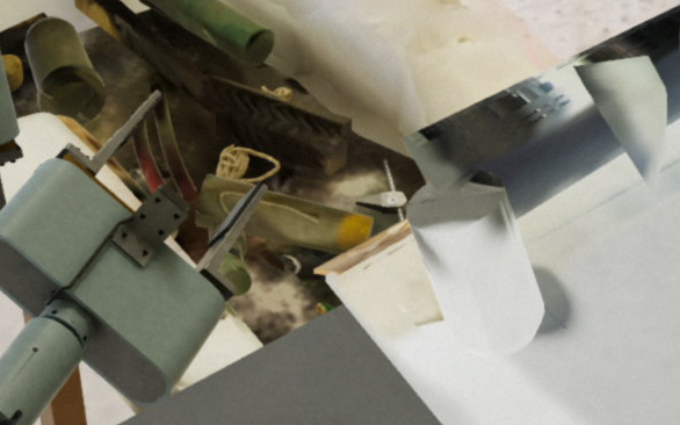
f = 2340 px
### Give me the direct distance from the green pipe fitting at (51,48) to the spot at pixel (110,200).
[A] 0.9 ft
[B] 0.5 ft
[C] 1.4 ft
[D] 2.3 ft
C

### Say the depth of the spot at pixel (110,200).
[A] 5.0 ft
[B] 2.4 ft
A

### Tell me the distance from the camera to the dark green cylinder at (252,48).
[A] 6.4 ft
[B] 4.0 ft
A

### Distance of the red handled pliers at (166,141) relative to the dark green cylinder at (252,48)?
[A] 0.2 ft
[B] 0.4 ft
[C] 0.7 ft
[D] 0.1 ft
B

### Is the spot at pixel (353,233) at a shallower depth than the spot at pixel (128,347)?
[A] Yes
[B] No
B

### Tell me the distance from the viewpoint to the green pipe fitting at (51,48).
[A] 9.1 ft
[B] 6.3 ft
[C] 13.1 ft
B

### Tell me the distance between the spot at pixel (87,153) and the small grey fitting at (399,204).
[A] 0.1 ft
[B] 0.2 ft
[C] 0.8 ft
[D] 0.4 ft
C

